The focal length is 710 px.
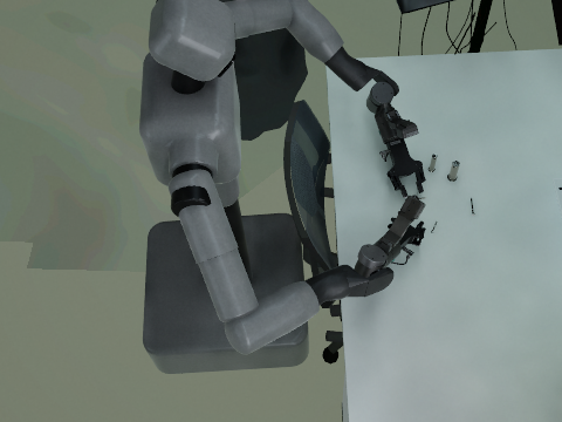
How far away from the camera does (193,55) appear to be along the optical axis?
131.2 centimetres

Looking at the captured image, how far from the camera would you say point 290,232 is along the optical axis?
2363 mm

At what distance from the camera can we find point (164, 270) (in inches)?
91.09

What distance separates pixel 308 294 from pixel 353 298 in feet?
0.989

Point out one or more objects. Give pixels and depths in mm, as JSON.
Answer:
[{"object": "chair", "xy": [310, 147], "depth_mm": 1919}]

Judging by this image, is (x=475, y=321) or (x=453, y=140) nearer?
(x=475, y=321)

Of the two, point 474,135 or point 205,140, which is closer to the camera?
point 205,140

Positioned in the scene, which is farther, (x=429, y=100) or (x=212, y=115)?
(x=429, y=100)

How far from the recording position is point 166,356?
2190mm

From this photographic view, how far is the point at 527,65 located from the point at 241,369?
4.217 ft

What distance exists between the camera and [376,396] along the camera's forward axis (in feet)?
5.261

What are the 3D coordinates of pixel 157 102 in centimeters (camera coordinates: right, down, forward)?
(-25.4, -22.2, 145.2)

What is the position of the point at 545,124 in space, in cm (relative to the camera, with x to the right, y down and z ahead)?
(71.7, -23.4, 196.3)

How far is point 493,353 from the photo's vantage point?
5.389 feet

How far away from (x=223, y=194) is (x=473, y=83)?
840mm

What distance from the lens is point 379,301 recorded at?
1.720 m

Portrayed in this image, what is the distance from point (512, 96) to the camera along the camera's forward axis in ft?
6.623

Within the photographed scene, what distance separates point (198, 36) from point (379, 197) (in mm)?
764
